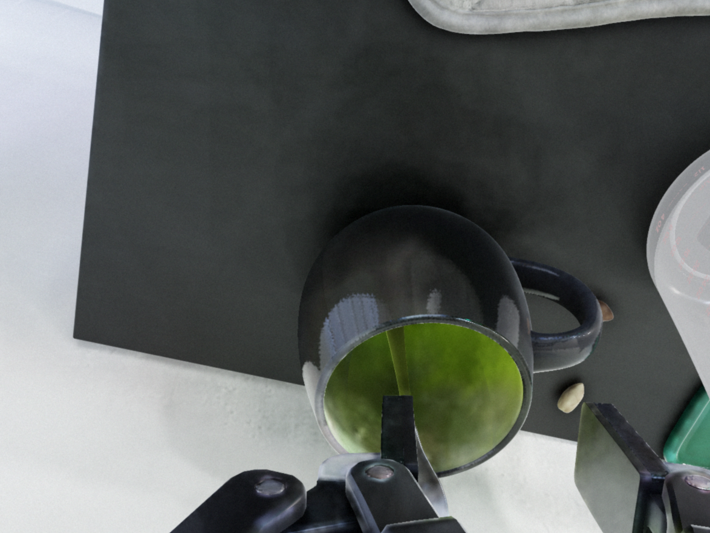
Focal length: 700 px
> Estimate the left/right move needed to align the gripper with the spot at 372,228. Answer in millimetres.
31 mm left
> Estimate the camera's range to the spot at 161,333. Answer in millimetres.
382 mm
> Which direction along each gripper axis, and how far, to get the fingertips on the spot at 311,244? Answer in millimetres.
62 mm left, 13 mm up, 199 mm forward
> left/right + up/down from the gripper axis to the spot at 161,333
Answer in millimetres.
147 mm left, 38 mm down
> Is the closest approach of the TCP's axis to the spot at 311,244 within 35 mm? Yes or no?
no
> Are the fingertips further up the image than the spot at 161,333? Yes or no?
no
